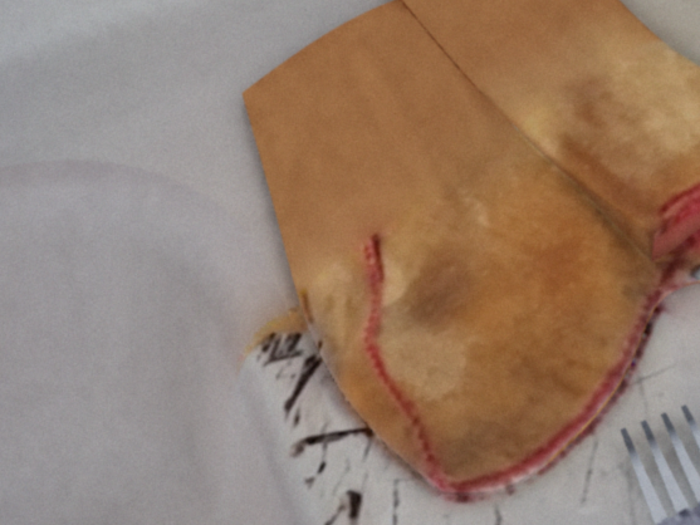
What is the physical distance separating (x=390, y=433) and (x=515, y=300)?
0.161 ft

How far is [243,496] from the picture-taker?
547 mm

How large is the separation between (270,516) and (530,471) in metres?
0.077

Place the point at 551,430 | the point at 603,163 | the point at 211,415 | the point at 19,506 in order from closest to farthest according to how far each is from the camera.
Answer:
the point at 551,430
the point at 603,163
the point at 211,415
the point at 19,506

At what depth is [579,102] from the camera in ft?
1.760

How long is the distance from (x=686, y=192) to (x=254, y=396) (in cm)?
12.5

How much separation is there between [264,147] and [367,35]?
5.1 centimetres

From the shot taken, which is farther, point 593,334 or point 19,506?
point 19,506

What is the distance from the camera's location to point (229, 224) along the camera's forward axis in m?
0.547

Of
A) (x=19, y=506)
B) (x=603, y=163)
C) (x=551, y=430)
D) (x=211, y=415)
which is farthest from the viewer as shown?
(x=19, y=506)

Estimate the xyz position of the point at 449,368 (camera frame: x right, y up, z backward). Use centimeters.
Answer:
(2.5, -2.7, -49.5)

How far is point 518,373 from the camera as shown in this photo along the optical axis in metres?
0.491

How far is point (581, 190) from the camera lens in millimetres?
524

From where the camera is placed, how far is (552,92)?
54.0cm

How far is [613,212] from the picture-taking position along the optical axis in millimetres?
514

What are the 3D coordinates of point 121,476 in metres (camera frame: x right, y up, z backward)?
(-0.071, -0.067, -0.609)

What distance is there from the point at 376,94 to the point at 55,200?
98 mm

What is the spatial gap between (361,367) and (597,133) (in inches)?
3.65

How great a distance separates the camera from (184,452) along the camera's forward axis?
59.7 centimetres

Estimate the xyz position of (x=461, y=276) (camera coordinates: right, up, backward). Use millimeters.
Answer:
(29, -4, -510)

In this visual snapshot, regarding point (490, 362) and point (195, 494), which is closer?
point (490, 362)

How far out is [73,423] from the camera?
1.999 feet

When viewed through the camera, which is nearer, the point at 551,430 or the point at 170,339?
the point at 551,430
